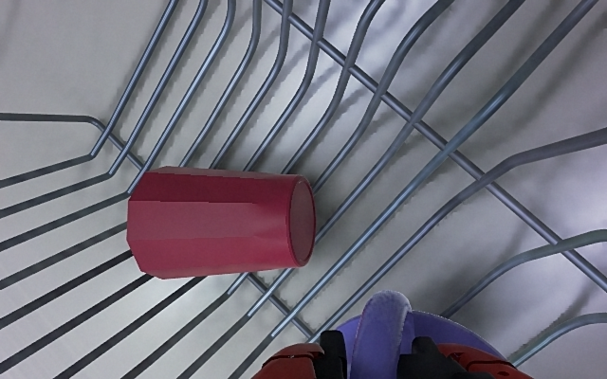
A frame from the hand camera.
1. Tell me whether the red cup sits left of the fingers. Reply YES or NO.
YES.
2. Which horizontal and vertical shift centers the end effector on the metal dish rack near (432, 15)? [inches] Roughly is fine.
1 in to the right / 3 in up.
3. How far does the hand need to go straight ahead to be even with the red cup? [inches] Roughly is fine.
2 in.
